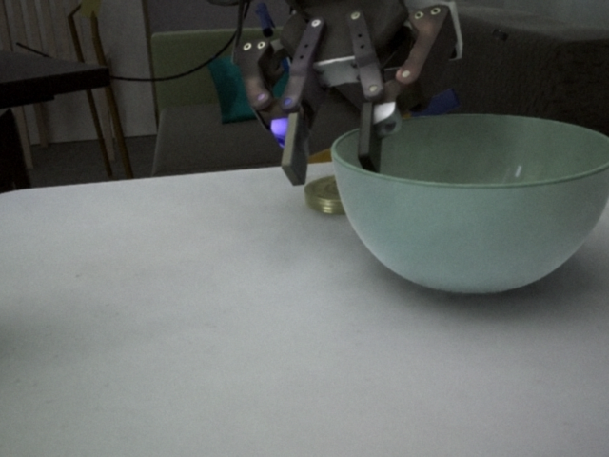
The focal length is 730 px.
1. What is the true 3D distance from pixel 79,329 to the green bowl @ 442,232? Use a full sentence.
From pixel 79,329 to the green bowl @ 442,232 it is 18.9 cm.
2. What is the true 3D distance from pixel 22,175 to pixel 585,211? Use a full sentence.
From pixel 22,175 to pixel 585,211 it is 67.6 cm.
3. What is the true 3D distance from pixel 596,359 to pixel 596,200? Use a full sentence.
From pixel 596,359 to pixel 596,200 it is 7.5 cm.
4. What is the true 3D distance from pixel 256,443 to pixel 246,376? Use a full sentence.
From pixel 256,443 to pixel 246,376 it is 4.8 cm.
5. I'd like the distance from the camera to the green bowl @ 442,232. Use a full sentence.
The green bowl @ 442,232 is at a depth of 33.7 cm.
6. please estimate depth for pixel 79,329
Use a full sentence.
Pixel 79,329 is at a depth of 37.1 cm.
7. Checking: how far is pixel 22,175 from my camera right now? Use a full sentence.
Pixel 22,175 is at a depth of 83.8 cm.
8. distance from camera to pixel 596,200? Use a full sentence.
The distance between the lens and pixel 596,200 is 34.4 cm.
